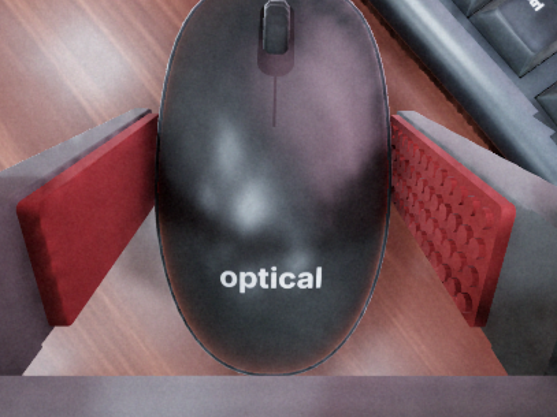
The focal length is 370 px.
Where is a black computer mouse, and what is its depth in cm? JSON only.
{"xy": [297, 245], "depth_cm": 7.8}
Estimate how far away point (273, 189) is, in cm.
7.8
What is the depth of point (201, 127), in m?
0.082
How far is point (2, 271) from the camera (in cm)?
4.8
